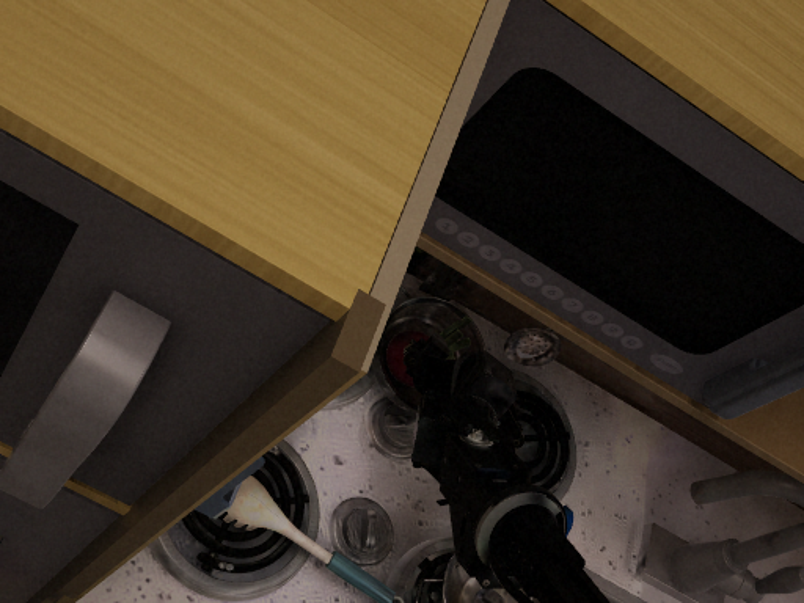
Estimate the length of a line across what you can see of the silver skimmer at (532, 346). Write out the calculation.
Physical size ≈ 4.7 cm
Endpoints: (504, 346), (560, 346)
Size in the image = 560 − 504 = 56 px
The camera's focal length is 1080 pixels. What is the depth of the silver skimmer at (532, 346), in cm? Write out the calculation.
Distance = focal length × physical size / size in the image = 1080 × 4.7 / 56 = 90.6 cm
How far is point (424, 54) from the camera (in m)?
0.44
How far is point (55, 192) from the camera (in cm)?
36.7
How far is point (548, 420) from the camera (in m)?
0.95
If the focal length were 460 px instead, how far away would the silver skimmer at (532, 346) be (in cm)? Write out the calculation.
Distance = focal length × physical size / size in the image = 460 × 4.7 / 56 = 38.6 cm
